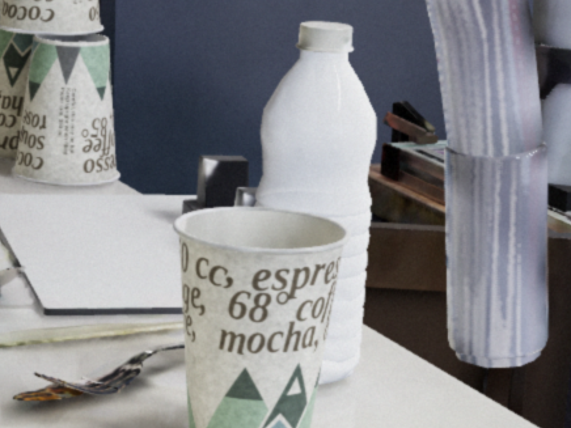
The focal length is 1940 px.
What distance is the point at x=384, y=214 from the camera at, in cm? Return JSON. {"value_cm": 222.4}
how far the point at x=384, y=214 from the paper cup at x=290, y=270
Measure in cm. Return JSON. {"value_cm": 129.5}
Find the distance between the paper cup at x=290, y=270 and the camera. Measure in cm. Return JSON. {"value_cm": 93.4}
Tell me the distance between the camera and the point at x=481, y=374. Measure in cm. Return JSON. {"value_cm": 171.1}
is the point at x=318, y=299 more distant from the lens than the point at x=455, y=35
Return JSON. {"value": true}
